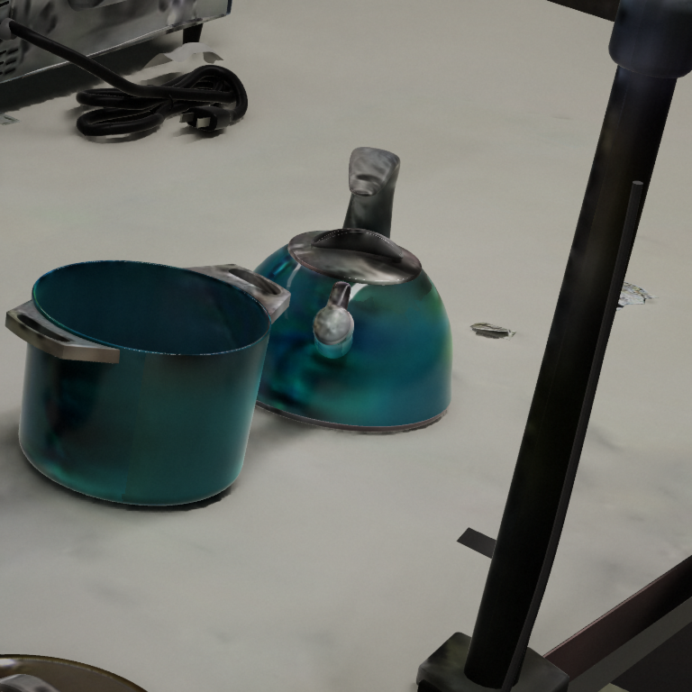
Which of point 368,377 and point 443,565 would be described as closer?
point 443,565

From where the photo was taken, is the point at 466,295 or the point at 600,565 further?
the point at 466,295

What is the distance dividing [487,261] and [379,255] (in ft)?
0.848

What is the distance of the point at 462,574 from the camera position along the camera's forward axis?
115.3 centimetres

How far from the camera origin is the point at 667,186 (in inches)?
69.10

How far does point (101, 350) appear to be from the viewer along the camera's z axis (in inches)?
44.06

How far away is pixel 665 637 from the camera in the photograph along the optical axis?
1.287 meters

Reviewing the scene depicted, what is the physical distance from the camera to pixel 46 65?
1665mm

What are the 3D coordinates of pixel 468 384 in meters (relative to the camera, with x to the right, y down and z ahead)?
(0.066, 0.021, 1.363)

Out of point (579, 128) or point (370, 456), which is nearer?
point (370, 456)

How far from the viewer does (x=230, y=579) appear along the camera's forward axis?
43.73 inches

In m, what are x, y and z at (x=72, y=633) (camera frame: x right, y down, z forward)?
(-0.113, 0.119, 1.044)

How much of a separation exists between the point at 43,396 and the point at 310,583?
15.1 centimetres

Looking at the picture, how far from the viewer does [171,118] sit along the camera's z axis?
5.610 ft

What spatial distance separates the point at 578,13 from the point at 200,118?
0.603 m

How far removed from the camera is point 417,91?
1.869 meters

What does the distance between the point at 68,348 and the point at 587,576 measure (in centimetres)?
26.5
